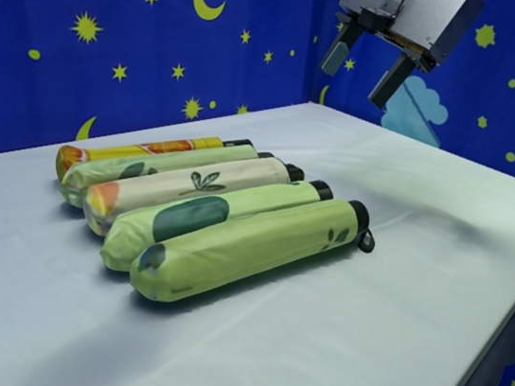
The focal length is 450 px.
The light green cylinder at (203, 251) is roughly 0.056 metres across.
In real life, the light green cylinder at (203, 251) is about 0.237 metres long.
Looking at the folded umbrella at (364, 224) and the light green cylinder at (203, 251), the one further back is the folded umbrella.
